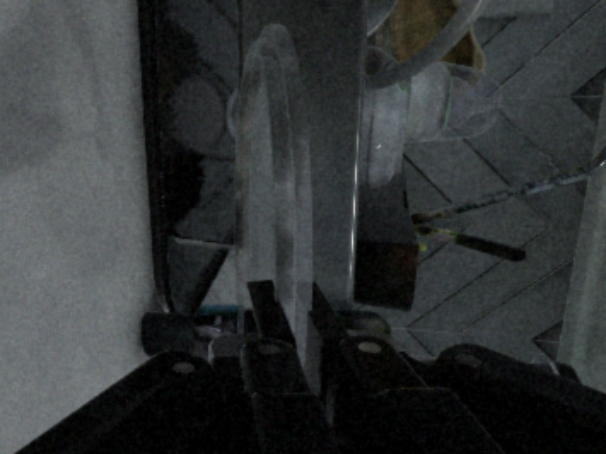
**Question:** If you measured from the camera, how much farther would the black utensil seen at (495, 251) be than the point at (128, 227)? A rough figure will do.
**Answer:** 3 in.

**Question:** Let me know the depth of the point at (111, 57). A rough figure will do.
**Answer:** 12 in.

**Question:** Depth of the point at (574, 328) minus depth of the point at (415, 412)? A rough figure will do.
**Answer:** 28 in.

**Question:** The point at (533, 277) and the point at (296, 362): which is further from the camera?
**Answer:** The point at (533, 277).

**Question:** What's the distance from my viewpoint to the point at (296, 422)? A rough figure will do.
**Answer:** 4 in.

